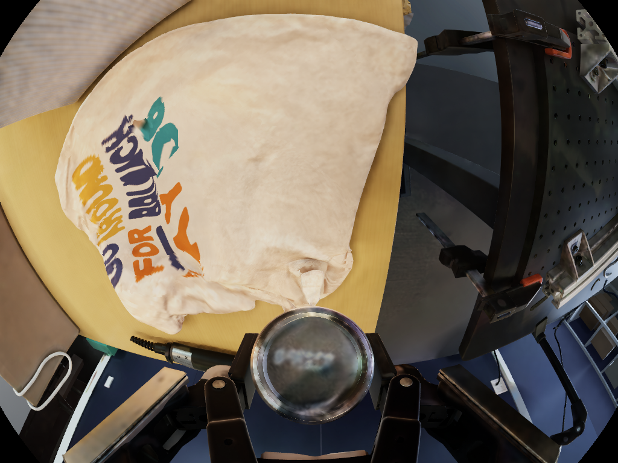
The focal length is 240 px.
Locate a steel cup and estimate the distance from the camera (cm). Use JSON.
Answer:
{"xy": [329, 380], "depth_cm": 8.0}

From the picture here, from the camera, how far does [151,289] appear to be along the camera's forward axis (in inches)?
10.14

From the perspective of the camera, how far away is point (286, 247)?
0.256m

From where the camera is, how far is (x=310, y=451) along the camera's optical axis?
1.180m

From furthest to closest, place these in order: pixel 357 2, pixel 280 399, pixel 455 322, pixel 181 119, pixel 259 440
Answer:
pixel 455 322, pixel 259 440, pixel 181 119, pixel 357 2, pixel 280 399

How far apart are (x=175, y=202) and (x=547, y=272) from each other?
455mm

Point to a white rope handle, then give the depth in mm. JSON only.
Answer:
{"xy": [70, 360], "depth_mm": 330}

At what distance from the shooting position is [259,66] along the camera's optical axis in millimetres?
169

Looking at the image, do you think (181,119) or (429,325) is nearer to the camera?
(181,119)

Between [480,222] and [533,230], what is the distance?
1.182 meters

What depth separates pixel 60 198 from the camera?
0.210m

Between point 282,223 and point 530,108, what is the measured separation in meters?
0.267

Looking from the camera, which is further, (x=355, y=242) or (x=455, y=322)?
(x=455, y=322)

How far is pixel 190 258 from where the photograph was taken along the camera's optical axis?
0.274 m

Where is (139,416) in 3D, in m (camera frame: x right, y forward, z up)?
(-0.052, 0.046, -0.056)

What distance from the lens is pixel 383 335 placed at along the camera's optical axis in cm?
155.8

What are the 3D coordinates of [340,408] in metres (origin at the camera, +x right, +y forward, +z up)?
(0.011, 0.071, -0.063)

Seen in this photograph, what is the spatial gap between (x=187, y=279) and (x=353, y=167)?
239 mm

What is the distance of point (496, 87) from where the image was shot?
30.45 inches
